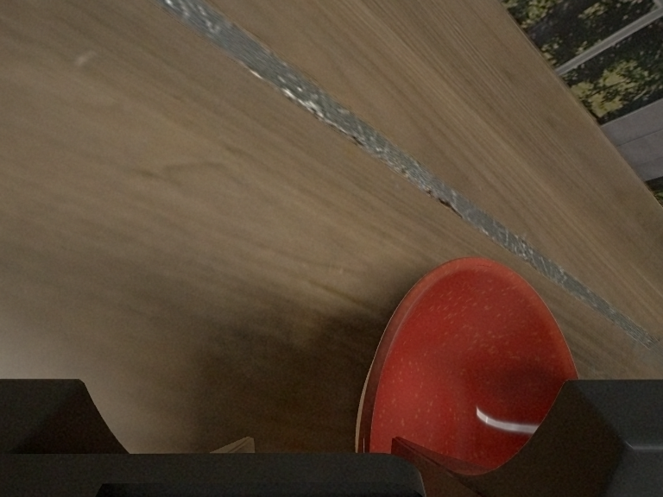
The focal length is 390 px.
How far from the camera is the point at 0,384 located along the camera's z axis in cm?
4.6

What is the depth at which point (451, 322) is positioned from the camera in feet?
0.708

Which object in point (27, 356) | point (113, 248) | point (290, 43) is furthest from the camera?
point (290, 43)

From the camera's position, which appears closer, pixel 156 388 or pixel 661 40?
pixel 156 388

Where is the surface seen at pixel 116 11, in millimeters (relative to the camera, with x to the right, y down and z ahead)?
(-90, -99, 163)

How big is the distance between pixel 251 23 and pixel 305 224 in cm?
11.0

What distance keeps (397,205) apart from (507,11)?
12.63 inches

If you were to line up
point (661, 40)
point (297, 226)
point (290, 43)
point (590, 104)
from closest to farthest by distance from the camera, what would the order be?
point (297, 226) → point (290, 43) → point (661, 40) → point (590, 104)

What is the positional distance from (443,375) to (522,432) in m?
0.055

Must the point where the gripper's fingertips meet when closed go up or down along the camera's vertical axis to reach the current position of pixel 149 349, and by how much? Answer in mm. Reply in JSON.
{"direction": "up", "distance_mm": 38}

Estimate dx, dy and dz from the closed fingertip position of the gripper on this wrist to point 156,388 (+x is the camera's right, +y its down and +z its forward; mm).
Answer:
(-61, -24, -5)

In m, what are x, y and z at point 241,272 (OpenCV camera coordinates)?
(-0.040, 0.010, 0.172)

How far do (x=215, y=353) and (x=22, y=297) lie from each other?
6.7cm

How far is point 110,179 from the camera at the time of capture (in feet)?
0.488

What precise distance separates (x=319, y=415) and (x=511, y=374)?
0.395 ft

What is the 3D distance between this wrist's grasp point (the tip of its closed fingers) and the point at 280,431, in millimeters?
27

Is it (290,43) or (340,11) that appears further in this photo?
(340,11)

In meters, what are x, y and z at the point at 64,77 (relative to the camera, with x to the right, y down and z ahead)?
(-0.100, -0.064, 0.147)

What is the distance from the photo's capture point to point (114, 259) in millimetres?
144

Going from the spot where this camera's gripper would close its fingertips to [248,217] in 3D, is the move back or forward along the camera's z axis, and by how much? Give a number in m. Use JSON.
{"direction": "forward", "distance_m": 0.032}

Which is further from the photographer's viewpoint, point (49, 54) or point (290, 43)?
point (290, 43)

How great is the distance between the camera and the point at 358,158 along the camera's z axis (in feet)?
0.758

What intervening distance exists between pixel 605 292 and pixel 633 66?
0.849 feet

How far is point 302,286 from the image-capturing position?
190 millimetres

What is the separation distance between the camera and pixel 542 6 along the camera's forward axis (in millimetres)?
405

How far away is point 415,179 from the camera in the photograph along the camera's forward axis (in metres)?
0.258

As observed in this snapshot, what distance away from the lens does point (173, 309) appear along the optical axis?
15.3 centimetres
